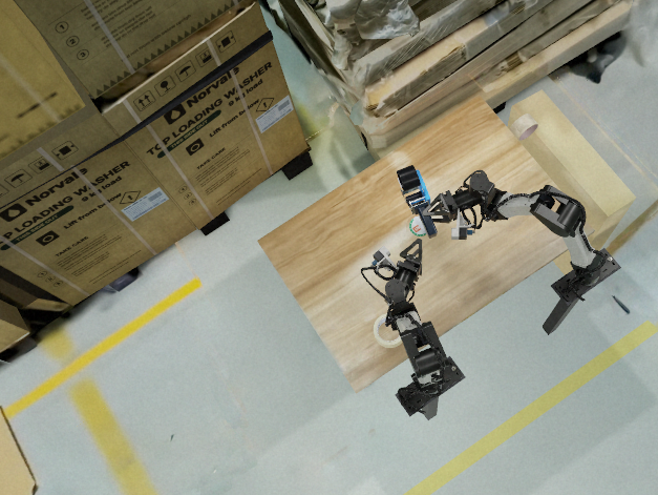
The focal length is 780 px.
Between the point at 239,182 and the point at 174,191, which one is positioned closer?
the point at 174,191

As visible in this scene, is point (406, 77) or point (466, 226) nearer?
point (466, 226)

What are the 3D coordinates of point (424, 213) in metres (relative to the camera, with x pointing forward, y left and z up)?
(2.360, -0.288, 0.101)

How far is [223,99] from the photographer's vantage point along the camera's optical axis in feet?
8.91

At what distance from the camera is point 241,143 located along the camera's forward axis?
3033mm

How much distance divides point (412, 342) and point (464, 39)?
1.28 metres

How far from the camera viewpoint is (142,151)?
264.9 cm

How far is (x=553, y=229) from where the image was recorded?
85.04 inches

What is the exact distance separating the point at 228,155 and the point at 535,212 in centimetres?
133.9

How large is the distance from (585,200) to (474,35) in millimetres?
713

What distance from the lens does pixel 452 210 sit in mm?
2355

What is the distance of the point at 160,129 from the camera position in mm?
2616

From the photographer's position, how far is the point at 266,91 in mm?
2857

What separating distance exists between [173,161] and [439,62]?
3.344 ft

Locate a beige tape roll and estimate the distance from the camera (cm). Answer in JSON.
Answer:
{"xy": [522, 130], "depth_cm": 259.7}

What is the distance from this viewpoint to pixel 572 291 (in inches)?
94.12

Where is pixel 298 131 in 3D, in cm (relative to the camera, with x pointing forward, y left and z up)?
(325.8, 12.7, 48.0)
